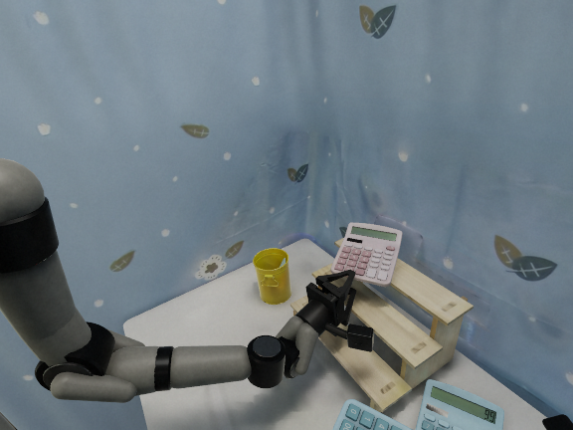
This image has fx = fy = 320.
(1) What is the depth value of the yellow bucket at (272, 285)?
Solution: 0.827 metres
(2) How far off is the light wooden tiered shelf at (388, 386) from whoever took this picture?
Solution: 0.594 metres
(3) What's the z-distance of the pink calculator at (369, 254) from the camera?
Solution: 0.697 metres
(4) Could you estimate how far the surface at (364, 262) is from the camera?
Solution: 0.684 metres
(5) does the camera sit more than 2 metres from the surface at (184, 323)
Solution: no
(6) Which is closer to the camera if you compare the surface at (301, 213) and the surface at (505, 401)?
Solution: the surface at (505, 401)
